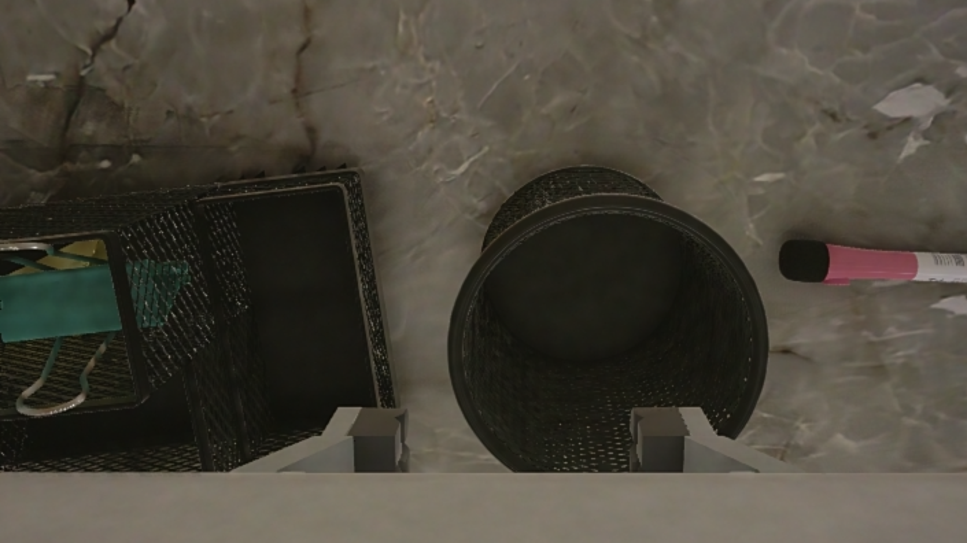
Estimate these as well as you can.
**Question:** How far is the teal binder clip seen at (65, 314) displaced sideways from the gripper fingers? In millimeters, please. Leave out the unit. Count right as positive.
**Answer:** -138

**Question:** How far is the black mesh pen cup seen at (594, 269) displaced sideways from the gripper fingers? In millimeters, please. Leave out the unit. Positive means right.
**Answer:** 28

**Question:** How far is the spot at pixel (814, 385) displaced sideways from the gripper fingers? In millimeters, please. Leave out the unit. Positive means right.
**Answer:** 120

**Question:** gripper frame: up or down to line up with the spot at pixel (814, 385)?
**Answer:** down

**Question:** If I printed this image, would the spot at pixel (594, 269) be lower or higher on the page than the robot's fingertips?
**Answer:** higher

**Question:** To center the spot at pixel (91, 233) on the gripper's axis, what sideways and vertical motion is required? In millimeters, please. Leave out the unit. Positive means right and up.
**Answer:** (-116, 37)

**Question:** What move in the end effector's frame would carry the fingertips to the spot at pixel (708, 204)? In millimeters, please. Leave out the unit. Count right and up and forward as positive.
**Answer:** (73, 31, 142)

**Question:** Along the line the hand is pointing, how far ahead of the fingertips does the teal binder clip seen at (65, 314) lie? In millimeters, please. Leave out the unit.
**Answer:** 67

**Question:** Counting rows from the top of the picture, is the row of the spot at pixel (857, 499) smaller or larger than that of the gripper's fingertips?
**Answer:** larger

